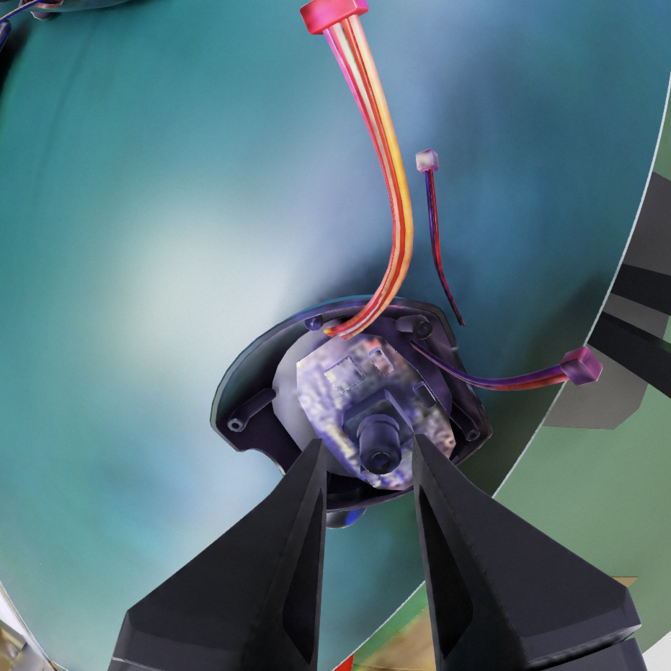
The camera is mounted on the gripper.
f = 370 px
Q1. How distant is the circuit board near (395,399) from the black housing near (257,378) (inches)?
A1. 1.9 inches

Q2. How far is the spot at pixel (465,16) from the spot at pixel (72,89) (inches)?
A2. 6.9 inches

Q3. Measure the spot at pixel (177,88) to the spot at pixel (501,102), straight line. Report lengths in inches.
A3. 5.0 inches

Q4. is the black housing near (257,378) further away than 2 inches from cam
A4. yep

